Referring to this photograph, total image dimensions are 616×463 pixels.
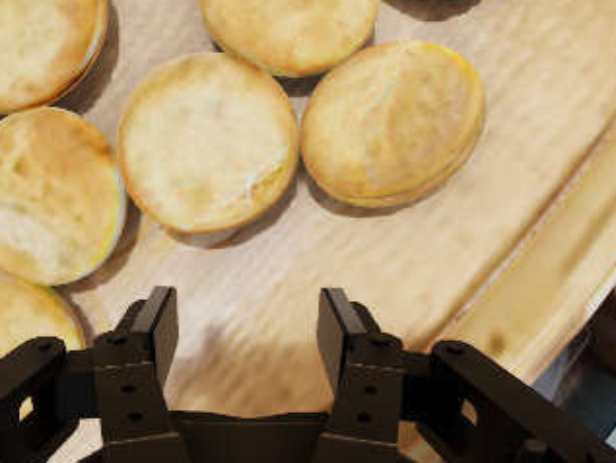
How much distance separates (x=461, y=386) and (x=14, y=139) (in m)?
0.215

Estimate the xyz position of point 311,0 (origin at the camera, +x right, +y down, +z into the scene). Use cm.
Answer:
(0.5, -11.7, 21.4)

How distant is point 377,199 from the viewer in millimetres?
203

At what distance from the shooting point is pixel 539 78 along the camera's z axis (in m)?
0.204

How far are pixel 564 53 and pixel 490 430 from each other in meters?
0.196

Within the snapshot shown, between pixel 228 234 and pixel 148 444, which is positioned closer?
pixel 148 444

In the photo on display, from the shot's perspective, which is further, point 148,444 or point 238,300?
point 238,300

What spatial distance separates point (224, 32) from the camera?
21.1cm

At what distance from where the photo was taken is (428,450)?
134mm

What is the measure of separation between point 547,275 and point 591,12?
0.153 m

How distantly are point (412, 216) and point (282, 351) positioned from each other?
8.6 cm

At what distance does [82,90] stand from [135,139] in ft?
0.170

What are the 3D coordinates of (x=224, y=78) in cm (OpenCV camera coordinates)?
(-3.9, -7.3, 20.8)

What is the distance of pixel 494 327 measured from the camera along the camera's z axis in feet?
0.481

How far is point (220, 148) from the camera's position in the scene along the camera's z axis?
21.4cm

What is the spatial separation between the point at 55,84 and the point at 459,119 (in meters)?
0.187

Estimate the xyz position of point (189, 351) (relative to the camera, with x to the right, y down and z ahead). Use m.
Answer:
(-0.065, 0.067, 0.245)

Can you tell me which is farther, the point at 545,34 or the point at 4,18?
the point at 545,34

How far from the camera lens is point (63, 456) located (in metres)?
0.241

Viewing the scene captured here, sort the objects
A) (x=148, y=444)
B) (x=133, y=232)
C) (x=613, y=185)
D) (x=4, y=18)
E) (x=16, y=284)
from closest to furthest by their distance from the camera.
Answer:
(x=148, y=444) → (x=613, y=185) → (x=4, y=18) → (x=16, y=284) → (x=133, y=232)

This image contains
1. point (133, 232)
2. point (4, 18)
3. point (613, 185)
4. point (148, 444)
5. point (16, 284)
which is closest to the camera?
point (148, 444)

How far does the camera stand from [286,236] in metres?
0.250

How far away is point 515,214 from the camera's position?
17.6cm
